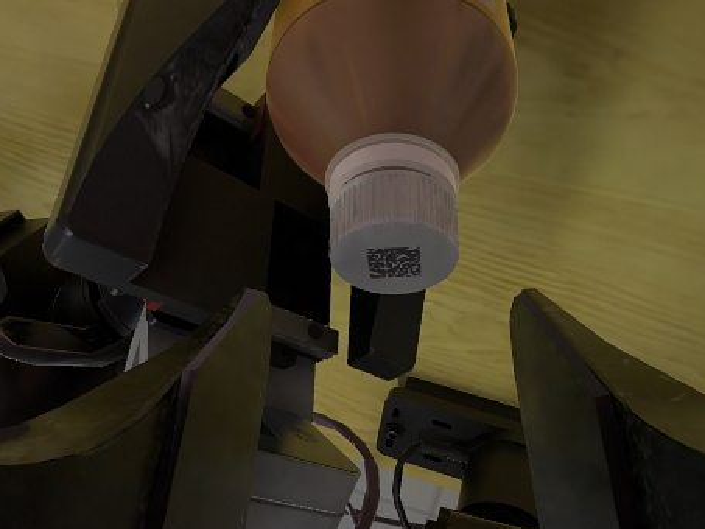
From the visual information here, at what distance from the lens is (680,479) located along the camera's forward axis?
0.068 m

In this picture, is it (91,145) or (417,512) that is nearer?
(91,145)

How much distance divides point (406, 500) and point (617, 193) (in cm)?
159.5

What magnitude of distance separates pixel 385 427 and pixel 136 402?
412 mm

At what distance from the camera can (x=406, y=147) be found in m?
0.143

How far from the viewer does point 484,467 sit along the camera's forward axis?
437 millimetres

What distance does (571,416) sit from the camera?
10.0 cm

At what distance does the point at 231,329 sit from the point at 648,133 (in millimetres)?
297

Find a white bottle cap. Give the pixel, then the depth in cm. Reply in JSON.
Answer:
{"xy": [397, 226], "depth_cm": 13.3}

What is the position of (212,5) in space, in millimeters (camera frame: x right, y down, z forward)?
(-36, -66, 170)

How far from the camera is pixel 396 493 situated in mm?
452

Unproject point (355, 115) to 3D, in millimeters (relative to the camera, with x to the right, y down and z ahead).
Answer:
(1, -33, 146)

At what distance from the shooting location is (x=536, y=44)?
1.095 ft

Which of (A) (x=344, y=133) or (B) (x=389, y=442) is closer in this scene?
(A) (x=344, y=133)

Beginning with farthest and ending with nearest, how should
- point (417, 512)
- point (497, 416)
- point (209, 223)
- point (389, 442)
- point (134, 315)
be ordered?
point (417, 512) → point (389, 442) → point (497, 416) → point (134, 315) → point (209, 223)

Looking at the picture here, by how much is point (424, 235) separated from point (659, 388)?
59mm

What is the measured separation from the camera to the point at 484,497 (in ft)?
1.363

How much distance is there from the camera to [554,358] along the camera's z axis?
4.27 inches
